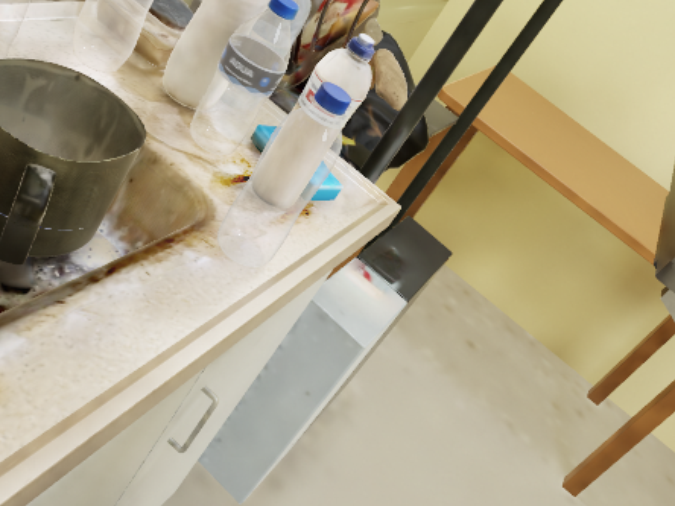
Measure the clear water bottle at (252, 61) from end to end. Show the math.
Real span ≈ 18.8 cm
Edges: (202, 147), (280, 16)
Span in pixels = √((280 - 202)² + (147 - 16)²) = 152 px
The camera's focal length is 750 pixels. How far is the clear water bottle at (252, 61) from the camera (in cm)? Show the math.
Depth = focal length · real span / span in pixels = 750 · 18.8 / 152 = 92.8 cm
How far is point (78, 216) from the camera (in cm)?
78.1
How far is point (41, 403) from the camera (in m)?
0.547
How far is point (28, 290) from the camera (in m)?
0.765
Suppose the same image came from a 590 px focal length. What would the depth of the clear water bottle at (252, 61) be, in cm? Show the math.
Depth = focal length · real span / span in pixels = 590 · 18.8 / 152 = 73.0 cm
